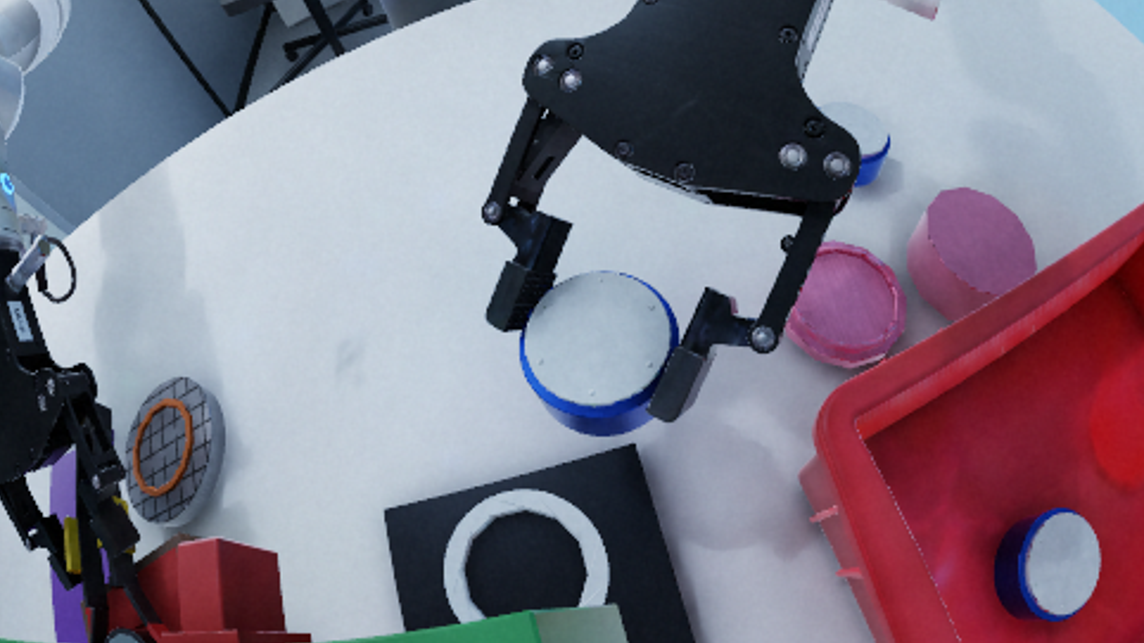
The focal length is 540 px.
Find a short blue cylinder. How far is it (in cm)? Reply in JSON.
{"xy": [566, 342], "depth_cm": 14.3}
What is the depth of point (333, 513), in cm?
21.1
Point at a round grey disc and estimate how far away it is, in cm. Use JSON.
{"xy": [193, 459], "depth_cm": 21.7}
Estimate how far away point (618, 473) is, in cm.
19.2
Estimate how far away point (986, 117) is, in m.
0.26
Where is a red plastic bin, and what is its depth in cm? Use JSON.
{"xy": [1069, 385], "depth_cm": 18.4}
